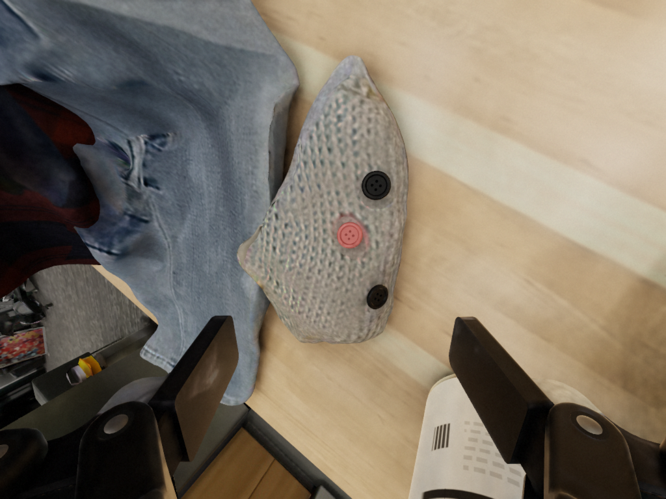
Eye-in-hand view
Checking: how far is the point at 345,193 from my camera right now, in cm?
14.5 cm
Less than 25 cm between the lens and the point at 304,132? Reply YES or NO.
YES
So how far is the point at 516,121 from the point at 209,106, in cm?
16.8 cm
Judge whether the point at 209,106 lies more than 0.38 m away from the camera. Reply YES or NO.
NO
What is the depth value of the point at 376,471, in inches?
9.5 in
